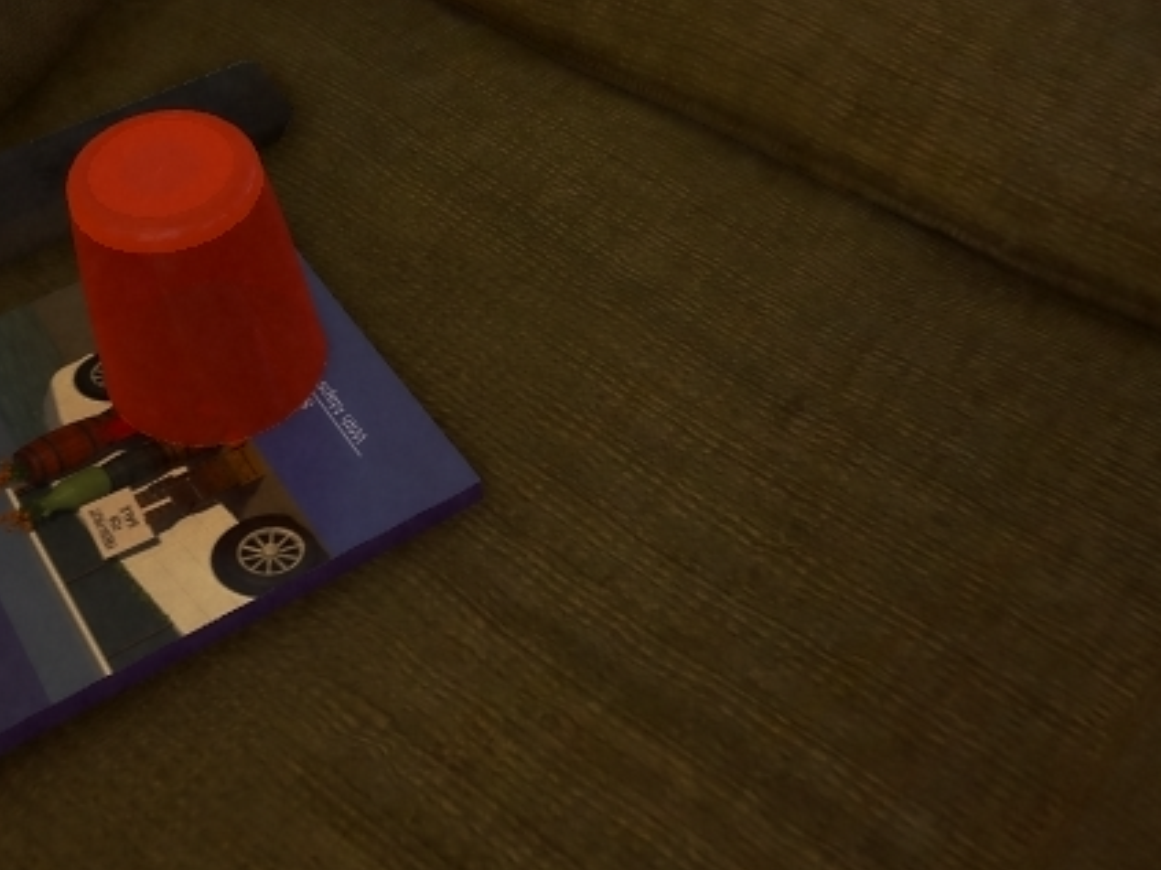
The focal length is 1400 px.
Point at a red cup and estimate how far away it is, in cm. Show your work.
Pixel: (251, 349)
Opposite edges: (134, 118), (240, 438)
Size in pixels = √((240 − 134)² + (438 − 118)²) = 337 px
Real size ≈ 10.3 cm
Depth = focal length × real size ÷ size in pixels = 1400 × 10.3 ÷ 337 = 42.8 cm
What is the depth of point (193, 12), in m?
0.60
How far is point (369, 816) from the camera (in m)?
0.38
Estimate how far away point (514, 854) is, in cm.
37.0
